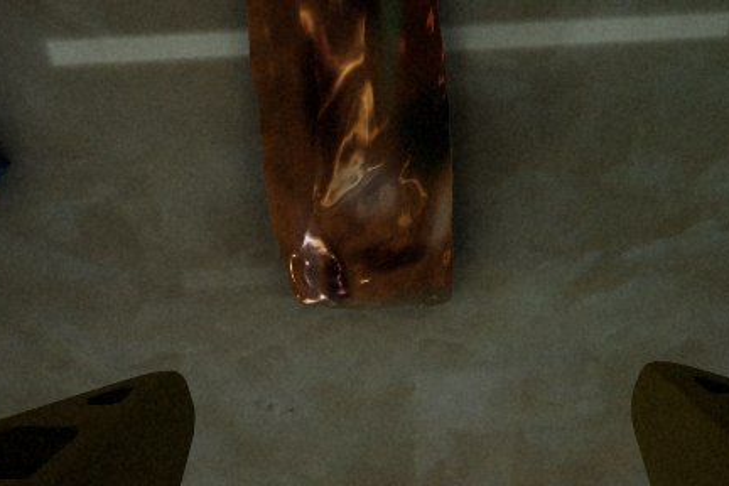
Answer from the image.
Prompt: Is the brown shiny snack bag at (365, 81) rightward of where the gripper currently is?
A. No
B. Yes
Response: A

Prompt: Should the hand be moved left or right to match up with the point at (679, 341)?
A. right
B. left
Response: A

Prompt: how far is the brown shiny snack bag in front of gripper along the direction its pointing
A. 6.9 centimeters
B. 16.1 centimeters
C. 10.5 centimeters
Response: A

